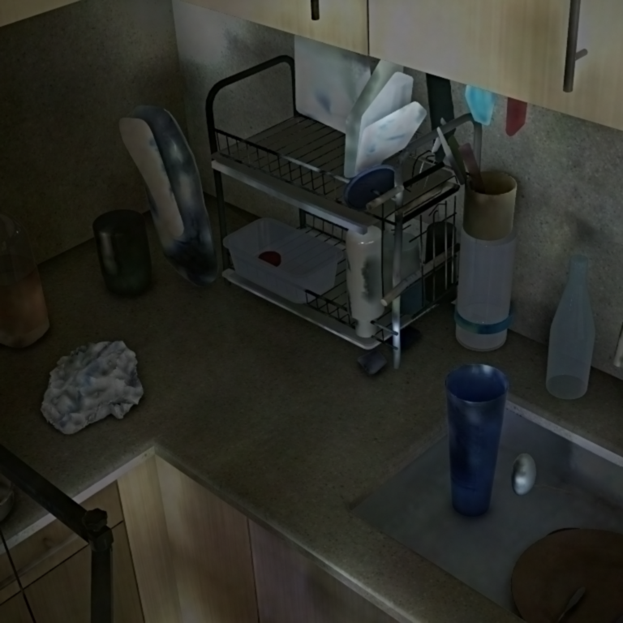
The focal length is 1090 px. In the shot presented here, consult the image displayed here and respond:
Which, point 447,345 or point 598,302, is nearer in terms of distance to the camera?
point 598,302

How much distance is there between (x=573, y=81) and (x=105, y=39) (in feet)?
3.764

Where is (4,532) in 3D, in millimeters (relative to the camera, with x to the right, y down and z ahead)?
(-452, 325, 1608)

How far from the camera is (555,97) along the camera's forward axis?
133.0cm

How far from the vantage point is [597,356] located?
1.851 metres

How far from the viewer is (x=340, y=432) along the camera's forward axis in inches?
69.18

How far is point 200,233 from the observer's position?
199.9 cm

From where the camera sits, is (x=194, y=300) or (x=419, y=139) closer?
(x=419, y=139)

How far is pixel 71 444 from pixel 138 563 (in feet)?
0.926

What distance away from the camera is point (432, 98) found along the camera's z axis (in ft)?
5.750

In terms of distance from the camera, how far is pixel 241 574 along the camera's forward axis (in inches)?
71.01

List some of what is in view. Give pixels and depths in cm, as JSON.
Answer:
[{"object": "cutlery cup", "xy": [478, 210], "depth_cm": 177.5}, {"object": "dish rack", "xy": [315, 184], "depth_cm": 187.3}, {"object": "bottle", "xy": [575, 354], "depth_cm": 174.4}, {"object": "small dark block", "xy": [372, 360], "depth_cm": 188.0}, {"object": "clear container", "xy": [307, 258], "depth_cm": 207.4}, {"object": "blue cup", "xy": [479, 455], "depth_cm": 167.7}]

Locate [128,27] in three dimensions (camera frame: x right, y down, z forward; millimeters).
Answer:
(-366, -569, 2185)

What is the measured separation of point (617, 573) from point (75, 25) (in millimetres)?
1387

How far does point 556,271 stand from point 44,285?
0.999 m

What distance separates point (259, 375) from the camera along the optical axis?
1.893 metres

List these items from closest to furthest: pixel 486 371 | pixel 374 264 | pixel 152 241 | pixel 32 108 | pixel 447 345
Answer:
pixel 486 371 → pixel 374 264 → pixel 447 345 → pixel 32 108 → pixel 152 241

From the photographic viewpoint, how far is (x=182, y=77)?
7.647 feet
